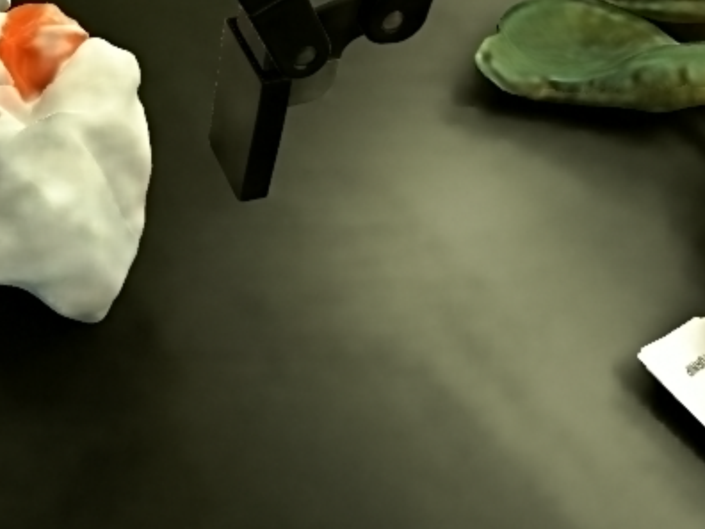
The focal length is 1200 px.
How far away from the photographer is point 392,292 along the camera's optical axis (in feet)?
1.011

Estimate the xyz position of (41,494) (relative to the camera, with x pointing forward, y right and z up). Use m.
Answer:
(0.251, -0.066, -0.049)

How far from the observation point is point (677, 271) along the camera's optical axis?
33.5 centimetres

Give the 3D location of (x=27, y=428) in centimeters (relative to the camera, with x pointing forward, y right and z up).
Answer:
(26.0, -7.2, -3.6)

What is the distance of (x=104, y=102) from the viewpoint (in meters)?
0.264

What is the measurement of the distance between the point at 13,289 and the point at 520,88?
157mm

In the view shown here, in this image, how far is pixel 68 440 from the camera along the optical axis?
26.1 centimetres

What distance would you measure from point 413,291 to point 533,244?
40mm

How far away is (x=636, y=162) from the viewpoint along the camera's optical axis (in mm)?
360

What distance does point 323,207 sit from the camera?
1.056 feet

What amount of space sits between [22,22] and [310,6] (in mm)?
98

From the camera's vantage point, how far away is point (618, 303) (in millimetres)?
323

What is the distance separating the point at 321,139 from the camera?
0.338 meters

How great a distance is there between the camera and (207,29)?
35.8cm

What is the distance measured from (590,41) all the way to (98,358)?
0.188m

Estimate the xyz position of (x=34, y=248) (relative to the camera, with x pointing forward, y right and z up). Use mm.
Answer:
(249, -67, 3)
